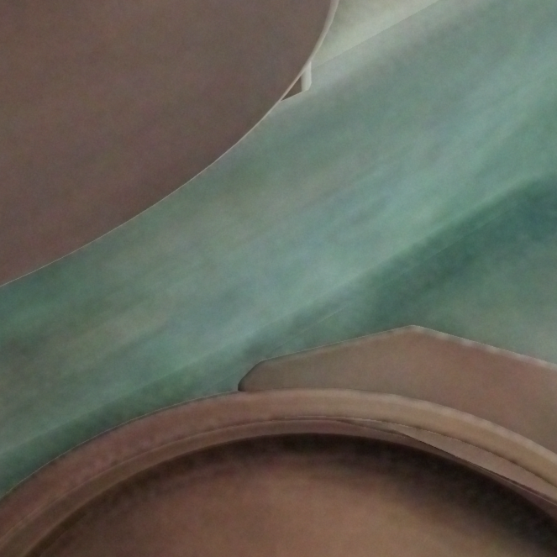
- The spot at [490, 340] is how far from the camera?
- 122 millimetres
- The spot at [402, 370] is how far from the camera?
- 64 millimetres
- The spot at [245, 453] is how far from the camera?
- 71 millimetres
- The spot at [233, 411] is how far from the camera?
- 63 millimetres
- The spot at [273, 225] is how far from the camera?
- 90 millimetres
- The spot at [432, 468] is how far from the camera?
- 71 millimetres
